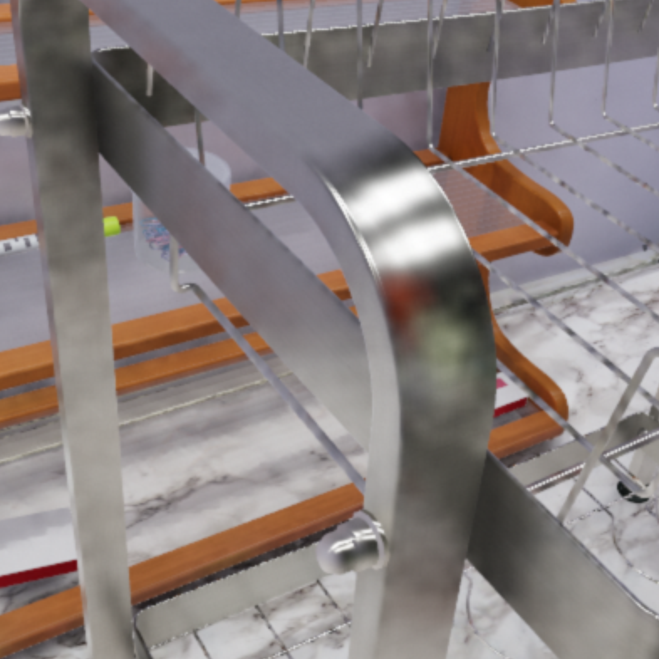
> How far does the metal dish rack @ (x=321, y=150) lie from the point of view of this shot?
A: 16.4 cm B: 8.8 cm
A
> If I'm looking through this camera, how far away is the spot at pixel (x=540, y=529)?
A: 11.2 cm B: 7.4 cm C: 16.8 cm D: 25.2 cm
C
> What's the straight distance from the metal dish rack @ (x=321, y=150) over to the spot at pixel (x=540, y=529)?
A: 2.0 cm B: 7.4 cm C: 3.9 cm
B
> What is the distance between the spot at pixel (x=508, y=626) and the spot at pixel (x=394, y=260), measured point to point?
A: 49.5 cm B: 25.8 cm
A
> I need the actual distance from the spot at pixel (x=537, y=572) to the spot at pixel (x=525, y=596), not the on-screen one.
0.9 cm
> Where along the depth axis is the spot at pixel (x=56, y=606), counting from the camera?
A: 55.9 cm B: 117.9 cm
A
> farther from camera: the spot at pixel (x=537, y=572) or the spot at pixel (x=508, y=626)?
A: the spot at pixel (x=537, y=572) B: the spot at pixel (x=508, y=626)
B
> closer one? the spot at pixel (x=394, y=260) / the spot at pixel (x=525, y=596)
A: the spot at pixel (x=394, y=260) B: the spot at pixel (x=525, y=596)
A
